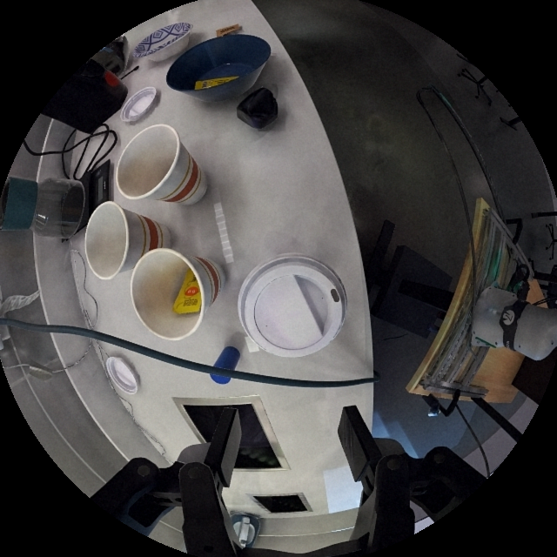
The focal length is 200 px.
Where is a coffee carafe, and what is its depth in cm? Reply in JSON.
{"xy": [62, 216], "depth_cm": 19.3}
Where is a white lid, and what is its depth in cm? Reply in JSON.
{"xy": [270, 312], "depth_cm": 15.0}
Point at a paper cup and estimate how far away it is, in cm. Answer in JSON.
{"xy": [157, 299], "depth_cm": 20.3}
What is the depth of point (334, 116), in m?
1.016
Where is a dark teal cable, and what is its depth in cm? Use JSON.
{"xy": [91, 332], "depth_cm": 13.3}
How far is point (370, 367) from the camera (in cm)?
28.9
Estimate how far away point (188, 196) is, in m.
0.224
